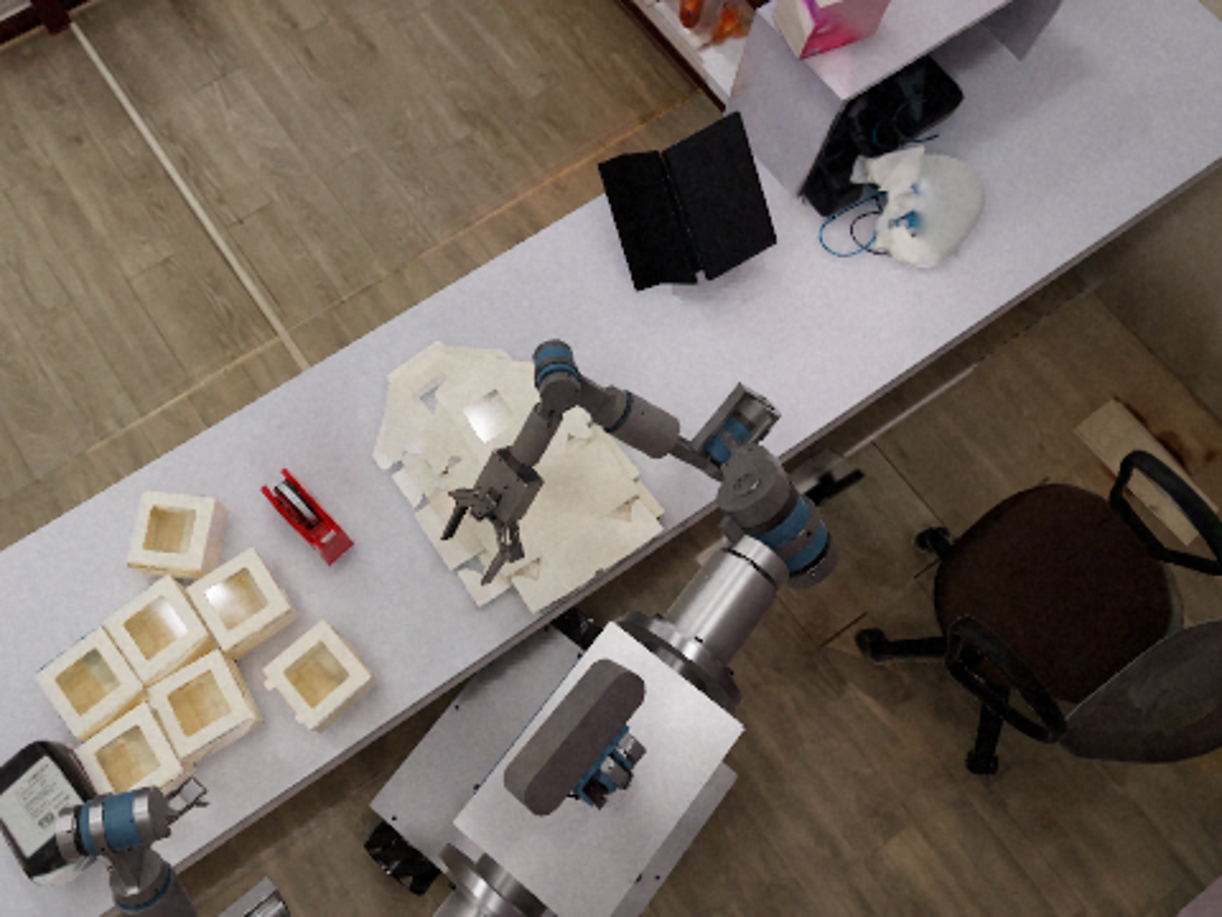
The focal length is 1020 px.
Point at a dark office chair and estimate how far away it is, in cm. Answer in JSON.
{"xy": [1055, 582], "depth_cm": 217.8}
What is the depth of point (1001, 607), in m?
2.165
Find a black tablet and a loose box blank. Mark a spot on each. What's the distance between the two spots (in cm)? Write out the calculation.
Black tablet: at (706, 197), depth ≈ 184.8 cm
Loose box blank: at (403, 406), depth ≈ 191.0 cm
Offset in the image plane ≈ 67.1 cm
Depth offset = 191.0 - 184.8 = 6.2 cm
Straight-line distance = √(offset in the image plane² + depth offset²) = √(67.1² + 6.2²) = 67.4 cm
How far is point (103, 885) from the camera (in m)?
1.652
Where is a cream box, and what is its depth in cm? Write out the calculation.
Location: (248, 599)
Edge pixels: (219, 565), (266, 641)
Apparent size = √((266 - 219)² + (641 - 565)²) = 89 px
Physical size ≈ 15.2 cm
Distance from the camera = focal length · physical size / apparent size = 1020 · 15.2 / 89 = 174.2 cm
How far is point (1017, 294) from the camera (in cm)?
200.1
